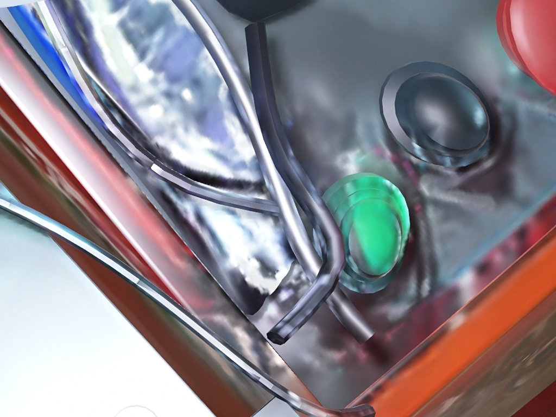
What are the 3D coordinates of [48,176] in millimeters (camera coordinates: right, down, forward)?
(-60, -8, 499)

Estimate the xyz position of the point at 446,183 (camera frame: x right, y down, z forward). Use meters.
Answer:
(0.047, -0.007, 0.530)

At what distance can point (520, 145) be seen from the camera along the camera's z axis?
537 millimetres

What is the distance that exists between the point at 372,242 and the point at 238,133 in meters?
0.050

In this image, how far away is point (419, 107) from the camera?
513mm

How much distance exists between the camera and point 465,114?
1.682ft

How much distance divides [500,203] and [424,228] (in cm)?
2.4

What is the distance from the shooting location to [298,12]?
1.715ft

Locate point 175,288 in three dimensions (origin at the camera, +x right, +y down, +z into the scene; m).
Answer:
(-0.026, 0.020, 0.473)

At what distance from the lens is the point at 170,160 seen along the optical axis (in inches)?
19.52

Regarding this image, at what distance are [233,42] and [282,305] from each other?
0.239 ft

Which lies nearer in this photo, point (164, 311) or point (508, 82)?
point (164, 311)

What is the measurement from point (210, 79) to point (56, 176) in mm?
52

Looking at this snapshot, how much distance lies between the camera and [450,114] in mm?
512

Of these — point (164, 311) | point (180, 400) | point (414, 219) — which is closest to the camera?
point (180, 400)

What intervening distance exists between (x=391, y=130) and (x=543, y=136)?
0.155 feet

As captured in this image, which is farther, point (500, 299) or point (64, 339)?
point (500, 299)

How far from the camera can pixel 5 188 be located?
467 millimetres

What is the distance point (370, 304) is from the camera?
521 millimetres

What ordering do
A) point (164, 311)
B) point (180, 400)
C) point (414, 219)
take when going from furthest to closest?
point (414, 219) > point (164, 311) > point (180, 400)

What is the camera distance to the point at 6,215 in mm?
464

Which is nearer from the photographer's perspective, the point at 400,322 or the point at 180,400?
the point at 180,400
